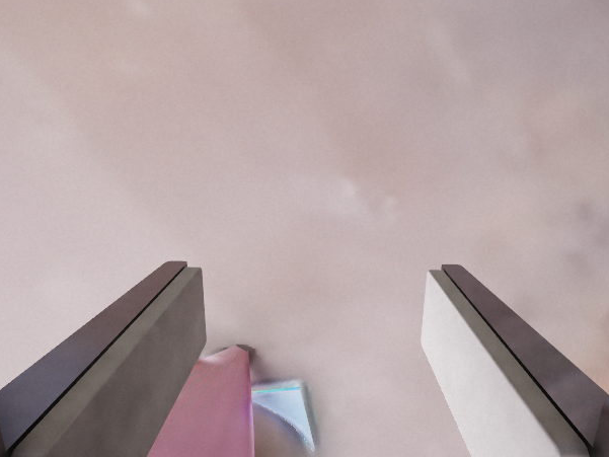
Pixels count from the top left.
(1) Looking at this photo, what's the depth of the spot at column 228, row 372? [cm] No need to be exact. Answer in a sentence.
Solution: The spot at column 228, row 372 is at a depth of 22 cm.
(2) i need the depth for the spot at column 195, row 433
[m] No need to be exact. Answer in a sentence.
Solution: Relative to the camera, the spot at column 195, row 433 sits at a depth of 0.21 m.
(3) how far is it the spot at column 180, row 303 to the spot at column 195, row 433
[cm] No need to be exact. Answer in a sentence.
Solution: The estimated distance from the spot at column 195, row 433 to the spot at column 180, row 303 is 18 cm.
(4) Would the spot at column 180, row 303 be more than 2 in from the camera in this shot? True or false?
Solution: true
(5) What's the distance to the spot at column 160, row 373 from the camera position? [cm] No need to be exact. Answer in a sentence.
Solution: Looking through the camera, the spot at column 160, row 373 is about 6 cm away.
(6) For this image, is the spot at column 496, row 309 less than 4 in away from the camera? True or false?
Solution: true
